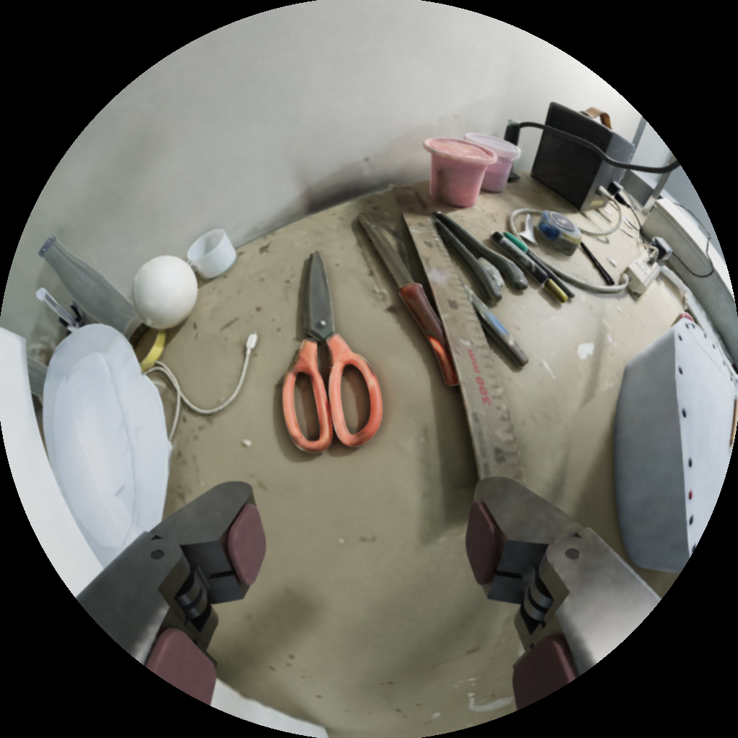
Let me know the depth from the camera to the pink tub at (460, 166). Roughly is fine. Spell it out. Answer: twenty-eight centimetres
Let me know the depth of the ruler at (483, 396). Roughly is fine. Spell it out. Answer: twenty-one centimetres
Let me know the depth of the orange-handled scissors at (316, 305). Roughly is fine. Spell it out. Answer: twenty-seven centimetres
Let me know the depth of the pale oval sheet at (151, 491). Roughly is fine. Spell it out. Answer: eighteen centimetres
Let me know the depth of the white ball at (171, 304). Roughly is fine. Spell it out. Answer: twenty-four centimetres
